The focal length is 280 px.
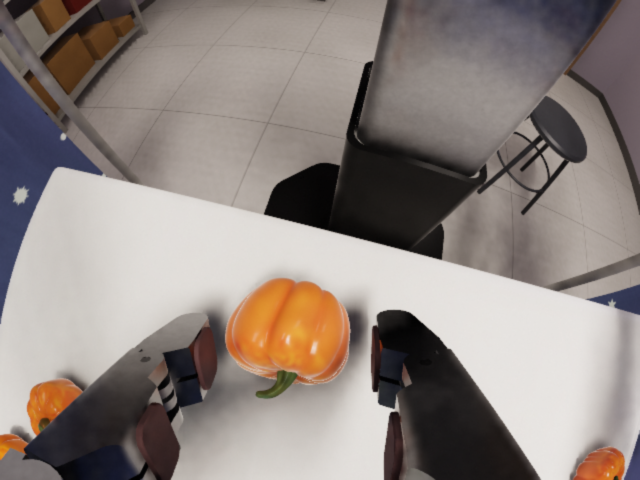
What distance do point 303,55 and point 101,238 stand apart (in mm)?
1546

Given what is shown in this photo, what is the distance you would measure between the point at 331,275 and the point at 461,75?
0.18 meters

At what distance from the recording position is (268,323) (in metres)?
0.15

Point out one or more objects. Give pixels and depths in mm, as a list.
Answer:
- orange pumpkin (260,328): 147 mm

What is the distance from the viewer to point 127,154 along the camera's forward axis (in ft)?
3.68

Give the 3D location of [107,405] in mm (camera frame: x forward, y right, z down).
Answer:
(64, -71, 55)

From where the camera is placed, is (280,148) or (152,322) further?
(280,148)

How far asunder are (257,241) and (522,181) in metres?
1.47

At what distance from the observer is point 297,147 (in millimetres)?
1154

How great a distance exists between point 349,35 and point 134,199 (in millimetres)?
1785

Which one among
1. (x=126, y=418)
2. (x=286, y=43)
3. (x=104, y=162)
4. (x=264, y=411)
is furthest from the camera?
(x=286, y=43)

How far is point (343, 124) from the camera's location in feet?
3.96

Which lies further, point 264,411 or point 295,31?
point 295,31

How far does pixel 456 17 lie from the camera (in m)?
0.11

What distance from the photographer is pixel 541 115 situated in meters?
0.73

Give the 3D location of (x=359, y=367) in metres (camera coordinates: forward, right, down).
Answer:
(0.214, 0.032, 0.104)

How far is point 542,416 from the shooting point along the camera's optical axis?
0.20 meters

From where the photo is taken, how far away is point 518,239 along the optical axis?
1.07 metres
